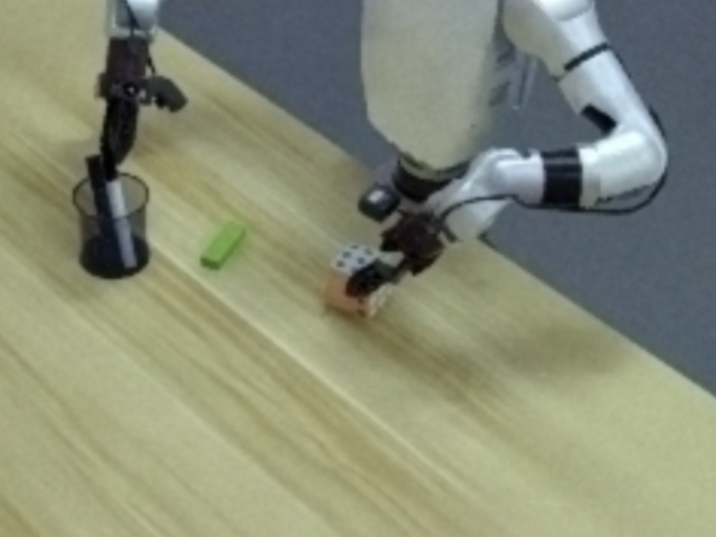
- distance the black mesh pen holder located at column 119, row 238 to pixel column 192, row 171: 0.22 m.
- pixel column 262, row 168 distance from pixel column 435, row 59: 0.31 m.
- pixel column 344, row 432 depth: 2.28 m.
